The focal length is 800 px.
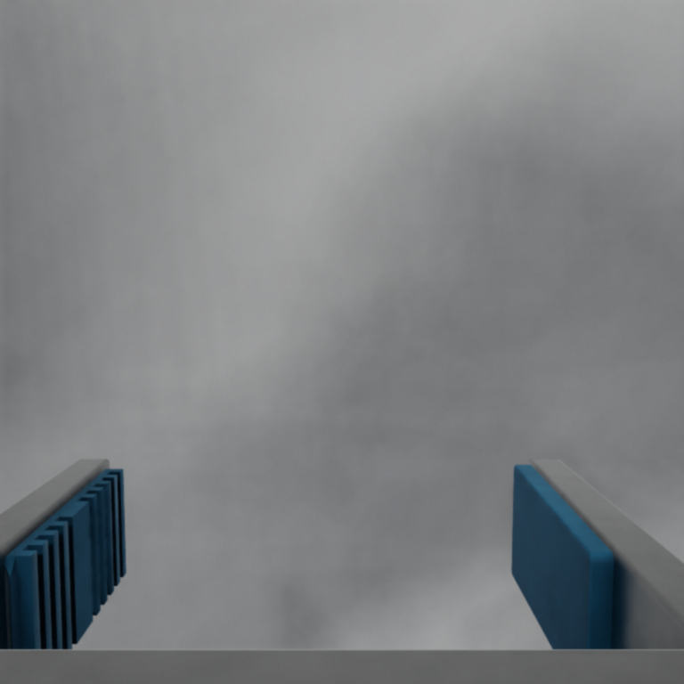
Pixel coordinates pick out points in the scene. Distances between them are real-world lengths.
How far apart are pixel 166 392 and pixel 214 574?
0.195ft

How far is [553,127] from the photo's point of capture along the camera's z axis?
214 mm

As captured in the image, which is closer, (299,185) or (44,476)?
(299,185)

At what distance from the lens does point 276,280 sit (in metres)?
0.233

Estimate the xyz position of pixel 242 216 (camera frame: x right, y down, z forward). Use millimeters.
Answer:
(-29, -36, 231)

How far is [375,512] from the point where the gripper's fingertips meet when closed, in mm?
92

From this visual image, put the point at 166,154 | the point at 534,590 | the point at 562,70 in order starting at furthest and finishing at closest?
the point at 166,154 > the point at 562,70 > the point at 534,590

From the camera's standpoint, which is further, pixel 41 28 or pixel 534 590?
pixel 41 28

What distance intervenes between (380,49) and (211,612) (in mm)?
177

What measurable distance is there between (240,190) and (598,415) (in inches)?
4.75

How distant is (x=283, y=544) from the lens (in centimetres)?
24.6

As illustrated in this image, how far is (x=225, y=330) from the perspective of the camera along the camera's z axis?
0.238 meters

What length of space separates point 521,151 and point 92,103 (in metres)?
0.124

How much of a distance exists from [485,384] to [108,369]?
0.376 feet

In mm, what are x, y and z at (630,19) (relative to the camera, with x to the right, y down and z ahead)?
(75, -84, 207)

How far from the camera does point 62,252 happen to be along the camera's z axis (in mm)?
242

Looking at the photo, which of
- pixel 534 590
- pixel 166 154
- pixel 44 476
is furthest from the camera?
pixel 44 476

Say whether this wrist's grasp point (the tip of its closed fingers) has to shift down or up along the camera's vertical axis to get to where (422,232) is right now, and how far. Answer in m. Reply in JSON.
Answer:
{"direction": "up", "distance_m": 0.064}

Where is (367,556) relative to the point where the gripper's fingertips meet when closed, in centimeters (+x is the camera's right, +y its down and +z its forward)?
(1.2, 3.2, 9.2)

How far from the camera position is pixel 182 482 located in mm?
247

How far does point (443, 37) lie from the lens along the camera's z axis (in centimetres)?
21.5

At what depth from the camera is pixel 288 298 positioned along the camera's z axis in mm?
233

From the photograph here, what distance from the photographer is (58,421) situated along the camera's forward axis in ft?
0.822

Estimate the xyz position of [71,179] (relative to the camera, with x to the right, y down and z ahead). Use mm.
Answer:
(-81, -48, 237)

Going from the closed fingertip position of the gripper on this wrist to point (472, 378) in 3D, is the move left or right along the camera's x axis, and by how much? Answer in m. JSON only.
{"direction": "right", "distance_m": 0.042}

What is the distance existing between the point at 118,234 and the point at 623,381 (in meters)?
0.153

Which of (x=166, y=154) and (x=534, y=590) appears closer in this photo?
(x=534, y=590)
